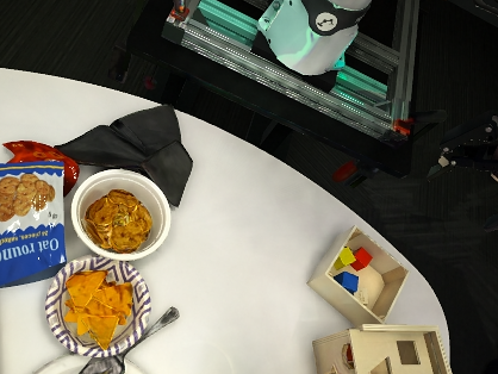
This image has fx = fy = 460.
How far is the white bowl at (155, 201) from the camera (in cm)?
71.3
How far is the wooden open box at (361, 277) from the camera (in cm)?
86.6
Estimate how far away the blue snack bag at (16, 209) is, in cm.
68.8
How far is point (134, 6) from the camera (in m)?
2.061
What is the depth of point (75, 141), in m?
0.805
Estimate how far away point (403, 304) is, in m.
0.876
